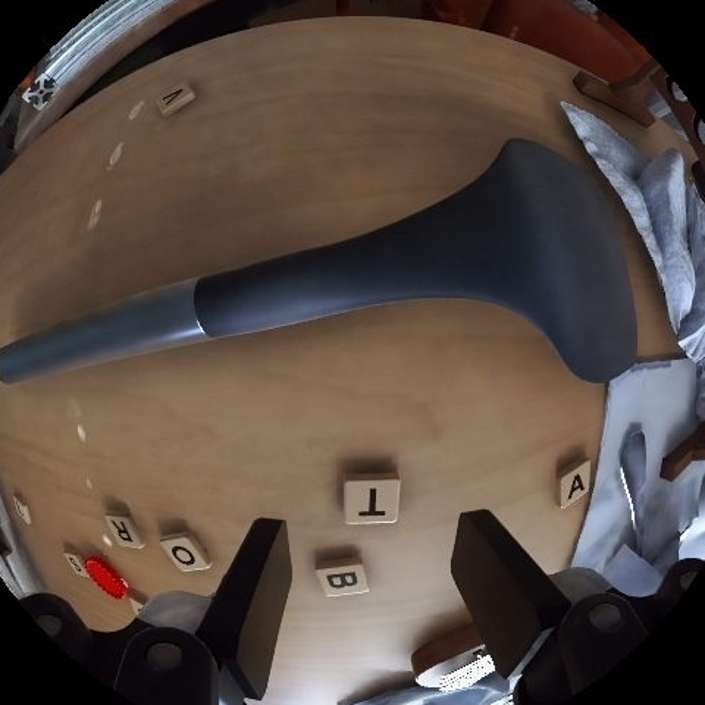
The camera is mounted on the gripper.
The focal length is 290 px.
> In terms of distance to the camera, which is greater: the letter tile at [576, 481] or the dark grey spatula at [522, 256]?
the letter tile
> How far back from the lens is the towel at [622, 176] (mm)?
79 mm
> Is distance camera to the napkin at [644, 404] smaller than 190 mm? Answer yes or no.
yes
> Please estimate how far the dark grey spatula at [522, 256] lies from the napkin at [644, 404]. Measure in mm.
134 mm
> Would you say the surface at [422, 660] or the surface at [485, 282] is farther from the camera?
the surface at [422, 660]
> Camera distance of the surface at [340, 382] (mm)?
92 mm
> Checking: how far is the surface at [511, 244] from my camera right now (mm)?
50 mm
